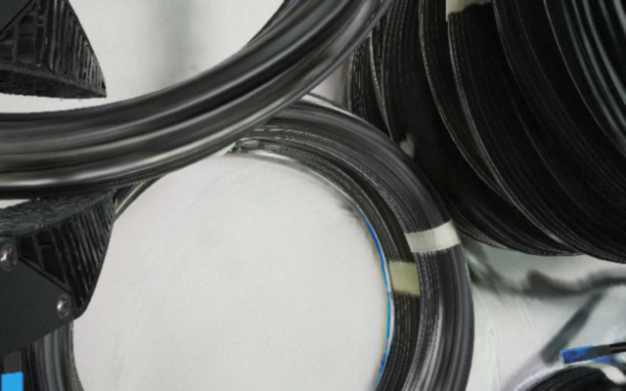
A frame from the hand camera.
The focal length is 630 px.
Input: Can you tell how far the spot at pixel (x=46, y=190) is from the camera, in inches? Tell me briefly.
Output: 6.7 inches or so.
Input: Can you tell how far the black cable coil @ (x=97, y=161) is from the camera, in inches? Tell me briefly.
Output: 6.4 inches or so.
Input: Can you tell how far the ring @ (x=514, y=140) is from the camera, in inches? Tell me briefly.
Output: 12.1 inches or so.
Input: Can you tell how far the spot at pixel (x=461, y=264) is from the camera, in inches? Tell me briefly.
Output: 15.7 inches or so.
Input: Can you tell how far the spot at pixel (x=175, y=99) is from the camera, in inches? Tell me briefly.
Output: 6.6 inches or so.
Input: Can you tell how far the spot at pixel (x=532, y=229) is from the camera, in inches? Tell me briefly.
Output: 15.2 inches or so.
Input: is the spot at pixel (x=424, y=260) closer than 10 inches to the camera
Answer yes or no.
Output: No.
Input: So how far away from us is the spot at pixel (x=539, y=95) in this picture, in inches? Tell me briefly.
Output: Close to 11.5 inches.
